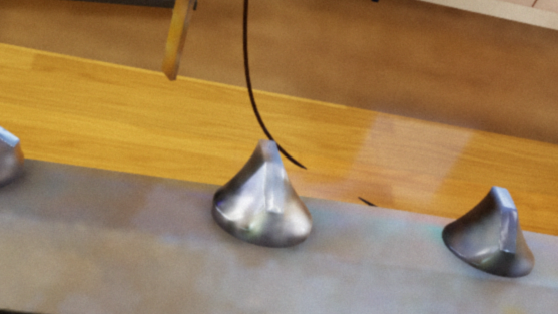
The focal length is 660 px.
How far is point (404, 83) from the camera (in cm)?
183.7
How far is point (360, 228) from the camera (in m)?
0.328
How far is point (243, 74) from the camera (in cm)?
170.4
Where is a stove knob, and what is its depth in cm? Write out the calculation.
Position in the image: (280, 217)
Opposite edges: (216, 222), (292, 185)
Span in the image = sqrt((292 - 216)^2 + (222 - 185)^2) = 85 px
Real span ≈ 3.9 cm
Depth = focal length * real span / span in the image = 660 * 3.9 / 85 = 30.3 cm
